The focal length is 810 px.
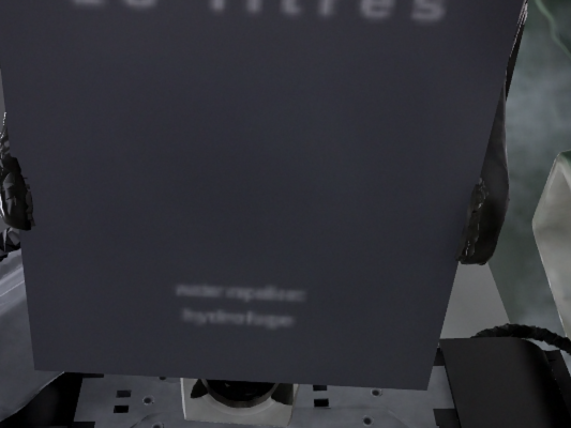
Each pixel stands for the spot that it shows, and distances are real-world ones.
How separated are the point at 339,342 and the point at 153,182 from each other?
43 mm

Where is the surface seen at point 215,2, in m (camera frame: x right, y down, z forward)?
(-0.009, -0.028, 0.107)

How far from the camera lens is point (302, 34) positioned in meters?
0.109

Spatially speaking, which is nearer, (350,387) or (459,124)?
(459,124)

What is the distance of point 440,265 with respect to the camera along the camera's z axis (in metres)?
0.131

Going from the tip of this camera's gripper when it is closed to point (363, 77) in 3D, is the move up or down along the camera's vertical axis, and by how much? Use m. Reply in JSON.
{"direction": "up", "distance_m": 0.034}

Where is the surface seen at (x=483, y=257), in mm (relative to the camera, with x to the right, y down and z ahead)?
(31, 7, 126)

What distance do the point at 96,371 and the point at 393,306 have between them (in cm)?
5.3

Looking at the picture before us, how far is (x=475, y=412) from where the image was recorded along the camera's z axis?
40.4 cm

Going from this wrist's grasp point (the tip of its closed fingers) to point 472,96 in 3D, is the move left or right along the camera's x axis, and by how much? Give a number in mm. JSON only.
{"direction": "right", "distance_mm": 26}

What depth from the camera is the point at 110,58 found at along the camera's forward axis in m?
0.111

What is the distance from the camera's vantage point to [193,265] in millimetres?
130

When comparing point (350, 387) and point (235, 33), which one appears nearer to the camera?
point (235, 33)

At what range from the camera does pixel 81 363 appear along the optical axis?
14.1cm

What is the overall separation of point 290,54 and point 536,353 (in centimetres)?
37.2

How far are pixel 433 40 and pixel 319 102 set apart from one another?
0.018m

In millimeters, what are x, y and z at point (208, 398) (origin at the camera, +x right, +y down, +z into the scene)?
(-20, 49, 215)

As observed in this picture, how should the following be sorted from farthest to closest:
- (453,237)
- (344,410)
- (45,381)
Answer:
(344,410) > (45,381) > (453,237)

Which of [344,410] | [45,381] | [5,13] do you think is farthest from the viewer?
[344,410]

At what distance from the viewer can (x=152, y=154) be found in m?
0.119

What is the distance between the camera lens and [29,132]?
117 mm

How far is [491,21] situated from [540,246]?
5.561 ft

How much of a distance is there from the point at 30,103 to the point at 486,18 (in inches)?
2.53

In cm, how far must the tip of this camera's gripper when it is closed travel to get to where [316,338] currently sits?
4.0

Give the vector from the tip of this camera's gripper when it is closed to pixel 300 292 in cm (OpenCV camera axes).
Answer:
(0.2, -0.2, 3.4)

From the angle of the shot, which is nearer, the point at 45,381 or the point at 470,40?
the point at 470,40

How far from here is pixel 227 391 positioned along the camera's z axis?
217mm
